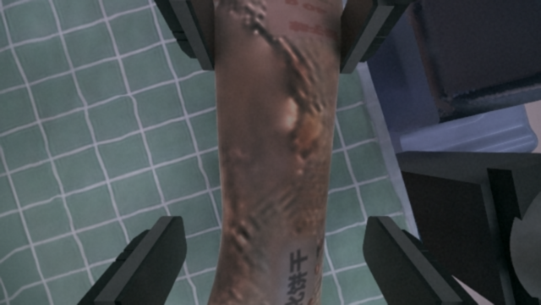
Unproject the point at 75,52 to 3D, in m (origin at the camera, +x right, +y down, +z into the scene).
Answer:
(-0.198, -0.101, 0.218)

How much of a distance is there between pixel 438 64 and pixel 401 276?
41.7 centimetres

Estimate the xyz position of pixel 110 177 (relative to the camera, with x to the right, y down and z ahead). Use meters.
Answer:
(-0.164, 0.026, 0.220)

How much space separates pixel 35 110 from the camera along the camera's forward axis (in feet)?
0.718

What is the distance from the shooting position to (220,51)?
8.9cm

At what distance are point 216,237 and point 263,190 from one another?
0.548 ft

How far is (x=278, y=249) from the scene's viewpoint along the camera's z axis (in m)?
0.080

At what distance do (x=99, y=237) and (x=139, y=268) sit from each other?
218 mm

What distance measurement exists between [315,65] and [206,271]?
0.224 m

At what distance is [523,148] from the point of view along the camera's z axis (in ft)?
1.826

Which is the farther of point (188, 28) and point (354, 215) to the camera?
point (354, 215)

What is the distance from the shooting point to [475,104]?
340 mm

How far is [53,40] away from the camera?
218 mm

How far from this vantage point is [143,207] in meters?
0.220

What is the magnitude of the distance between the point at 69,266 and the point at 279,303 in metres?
0.259

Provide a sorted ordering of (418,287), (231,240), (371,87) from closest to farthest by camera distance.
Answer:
(418,287), (231,240), (371,87)

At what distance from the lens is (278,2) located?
3.35 inches

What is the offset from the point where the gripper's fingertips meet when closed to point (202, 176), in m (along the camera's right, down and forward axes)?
(-0.072, -0.009, 0.127)

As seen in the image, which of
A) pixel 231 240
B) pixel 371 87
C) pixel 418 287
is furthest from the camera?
pixel 371 87

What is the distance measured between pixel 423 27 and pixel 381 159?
0.973 ft

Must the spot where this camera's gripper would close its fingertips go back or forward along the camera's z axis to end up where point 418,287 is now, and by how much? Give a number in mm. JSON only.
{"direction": "back", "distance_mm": 35}

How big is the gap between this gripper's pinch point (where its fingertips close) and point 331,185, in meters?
0.141

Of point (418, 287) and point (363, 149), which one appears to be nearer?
point (418, 287)

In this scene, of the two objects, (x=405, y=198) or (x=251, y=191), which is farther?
(x=405, y=198)

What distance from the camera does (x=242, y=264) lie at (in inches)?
3.11

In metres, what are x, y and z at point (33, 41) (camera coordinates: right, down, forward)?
(-0.238, -0.112, 0.216)

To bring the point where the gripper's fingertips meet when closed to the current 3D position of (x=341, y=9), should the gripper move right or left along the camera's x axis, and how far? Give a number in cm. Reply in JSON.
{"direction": "right", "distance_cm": 3.1}
